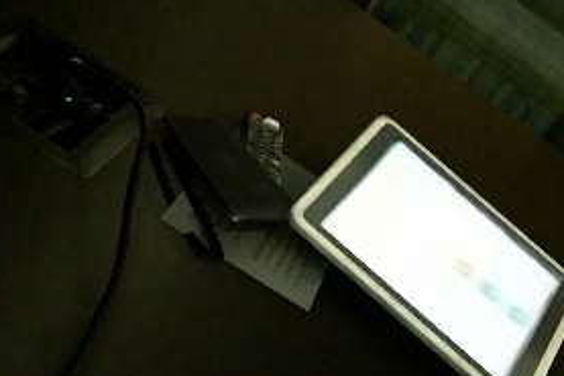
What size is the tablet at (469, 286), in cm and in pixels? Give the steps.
Actual size ≈ 27.3 cm
Opposite edges: (330, 164), (553, 359)
Size in the image = √((553 - 330)² + (359 - 164)²) = 296 px
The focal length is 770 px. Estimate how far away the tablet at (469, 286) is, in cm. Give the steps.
Distance from the camera = focal length × actual size / size in the image = 770 × 27.3 / 296 = 71.0 cm
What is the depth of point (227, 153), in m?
0.70
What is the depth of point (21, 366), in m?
0.48
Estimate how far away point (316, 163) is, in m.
0.81
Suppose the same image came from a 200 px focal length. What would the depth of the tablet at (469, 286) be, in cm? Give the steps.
Distance from the camera = focal length × actual size / size in the image = 200 × 27.3 / 296 = 18.4 cm
